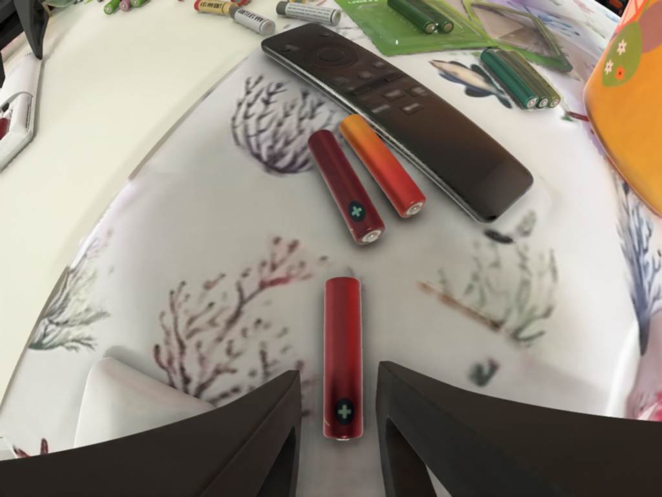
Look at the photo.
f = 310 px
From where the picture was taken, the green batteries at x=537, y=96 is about 4.7 inches away.
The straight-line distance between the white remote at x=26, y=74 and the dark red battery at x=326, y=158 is 11.7 inches.
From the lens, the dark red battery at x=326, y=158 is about 3.9 inches away.
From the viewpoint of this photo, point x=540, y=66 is 5.9 inches away.
